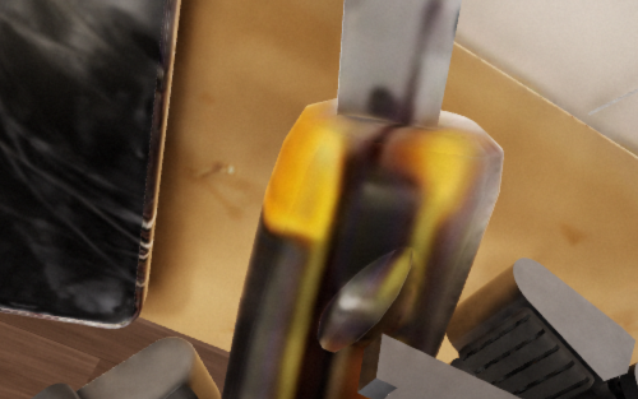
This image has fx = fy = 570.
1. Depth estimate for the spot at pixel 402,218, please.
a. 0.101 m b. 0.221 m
a
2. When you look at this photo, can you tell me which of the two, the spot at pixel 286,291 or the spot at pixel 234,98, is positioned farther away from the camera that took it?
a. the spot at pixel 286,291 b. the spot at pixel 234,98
b
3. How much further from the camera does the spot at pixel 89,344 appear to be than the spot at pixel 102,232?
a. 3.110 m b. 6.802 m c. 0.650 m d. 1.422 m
d
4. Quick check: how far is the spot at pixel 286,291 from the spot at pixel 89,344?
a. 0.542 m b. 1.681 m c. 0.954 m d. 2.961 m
b
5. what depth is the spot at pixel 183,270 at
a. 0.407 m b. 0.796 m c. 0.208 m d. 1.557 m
c
